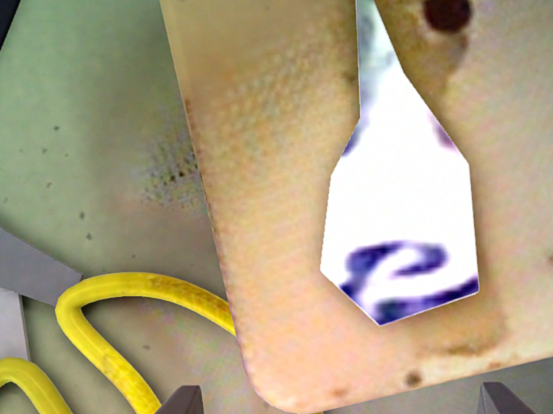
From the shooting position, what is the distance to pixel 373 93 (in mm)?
133

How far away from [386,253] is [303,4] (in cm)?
5.2

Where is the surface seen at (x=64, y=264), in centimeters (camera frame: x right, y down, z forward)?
(-7.3, 2.0, 26.0)

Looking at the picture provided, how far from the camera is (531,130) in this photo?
5.51 inches

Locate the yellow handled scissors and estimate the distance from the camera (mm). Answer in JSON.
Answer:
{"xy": [39, 274], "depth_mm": 260}

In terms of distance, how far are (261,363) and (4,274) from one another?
151mm

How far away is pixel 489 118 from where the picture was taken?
5.53 inches

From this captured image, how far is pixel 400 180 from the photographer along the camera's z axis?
0.423 ft

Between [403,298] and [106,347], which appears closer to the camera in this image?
[403,298]

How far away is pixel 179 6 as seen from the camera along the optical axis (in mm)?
146

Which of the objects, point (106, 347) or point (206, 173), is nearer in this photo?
point (206, 173)

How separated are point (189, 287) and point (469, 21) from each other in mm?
147

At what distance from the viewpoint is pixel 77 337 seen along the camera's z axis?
0.256m

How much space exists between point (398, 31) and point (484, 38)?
1.7 cm

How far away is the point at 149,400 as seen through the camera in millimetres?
255

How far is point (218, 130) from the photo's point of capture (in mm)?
144

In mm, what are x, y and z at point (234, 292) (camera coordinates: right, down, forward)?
(-8, 16, 142)
